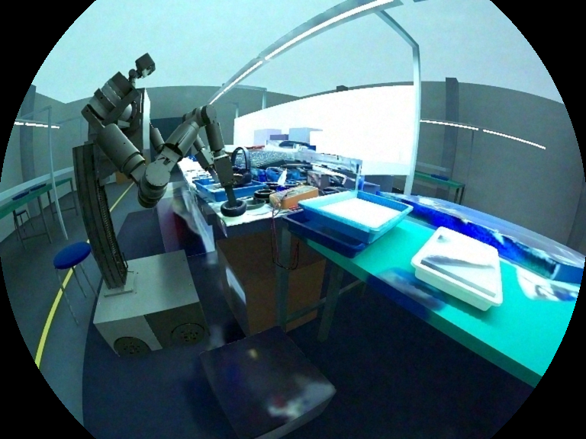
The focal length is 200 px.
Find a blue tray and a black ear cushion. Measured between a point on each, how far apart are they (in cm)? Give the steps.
Blue tray: pixel (365, 213), depth ≈ 59.8 cm
Black ear cushion: pixel (243, 204), depth ≈ 62.3 cm
Offset in the image plane ≈ 37.9 cm
Depth offset = 62.3 - 59.8 = 2.5 cm
Total distance = √(offset in the image plane² + depth offset²) = √(37.9² + 2.5²) = 38.0 cm
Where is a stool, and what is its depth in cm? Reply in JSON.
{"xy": [70, 255], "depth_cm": 68.5}
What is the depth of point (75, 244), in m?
0.801
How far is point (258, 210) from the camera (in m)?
0.709
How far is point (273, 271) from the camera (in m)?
0.875
